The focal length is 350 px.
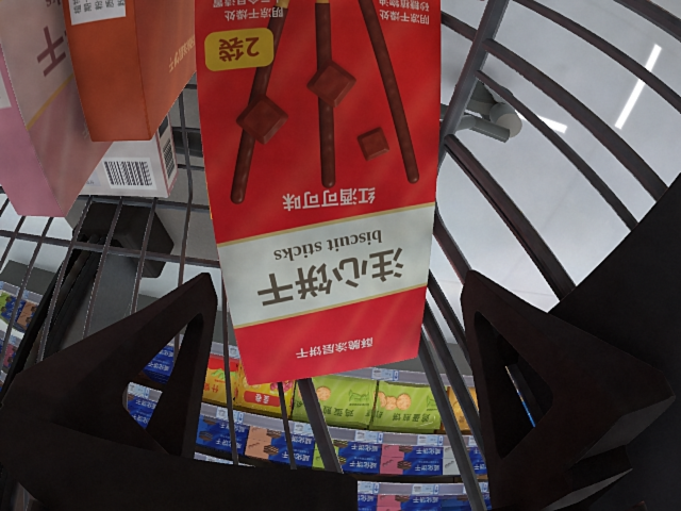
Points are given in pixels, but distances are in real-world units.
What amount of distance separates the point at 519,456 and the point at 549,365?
2.9 cm

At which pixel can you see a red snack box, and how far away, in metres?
[320, 283], 0.128 metres

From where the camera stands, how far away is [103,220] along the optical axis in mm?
506

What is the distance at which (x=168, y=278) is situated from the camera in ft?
3.692

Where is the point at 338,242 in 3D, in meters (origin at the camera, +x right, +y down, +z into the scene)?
(-0.001, -0.005, 0.123)

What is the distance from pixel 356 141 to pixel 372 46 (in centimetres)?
3.2

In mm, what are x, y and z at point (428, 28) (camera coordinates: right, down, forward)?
(29, -76, 96)

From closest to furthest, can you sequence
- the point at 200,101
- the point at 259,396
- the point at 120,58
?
1. the point at 120,58
2. the point at 200,101
3. the point at 259,396

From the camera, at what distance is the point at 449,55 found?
0.492 meters

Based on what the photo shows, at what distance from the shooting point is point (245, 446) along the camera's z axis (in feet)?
3.242

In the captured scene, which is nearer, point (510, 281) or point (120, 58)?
point (120, 58)

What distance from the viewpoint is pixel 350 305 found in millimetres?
136

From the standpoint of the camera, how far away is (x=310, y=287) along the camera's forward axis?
128 millimetres

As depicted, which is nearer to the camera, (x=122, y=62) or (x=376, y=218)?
(x=122, y=62)

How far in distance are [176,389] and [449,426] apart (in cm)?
14.1

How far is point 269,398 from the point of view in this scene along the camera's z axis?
1083 mm

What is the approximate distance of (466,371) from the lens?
1.201 meters

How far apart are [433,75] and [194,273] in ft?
3.630
